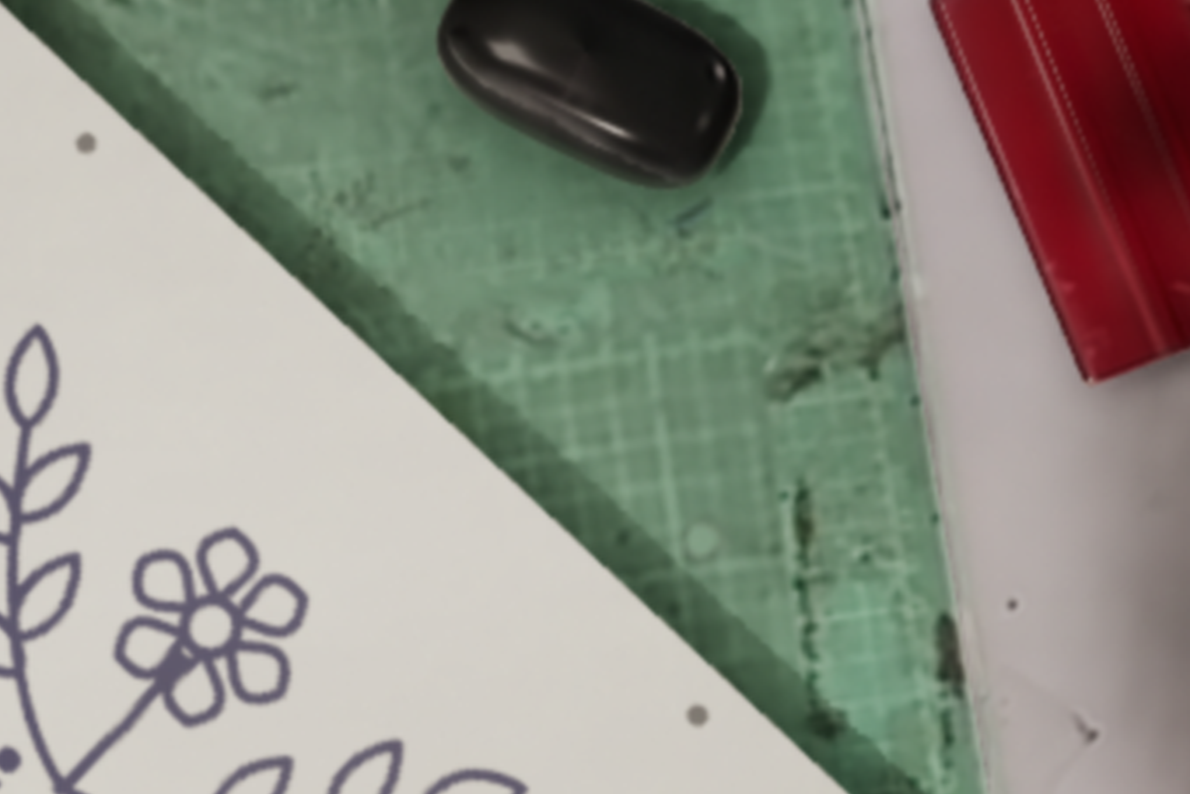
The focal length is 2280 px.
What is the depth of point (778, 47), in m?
0.549
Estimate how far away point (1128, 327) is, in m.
0.540
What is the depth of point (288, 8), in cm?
54.8
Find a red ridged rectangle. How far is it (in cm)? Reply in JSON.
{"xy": [1167, 180], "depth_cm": 54.5}
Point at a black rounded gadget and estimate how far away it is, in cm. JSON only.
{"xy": [551, 19], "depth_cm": 51.8}
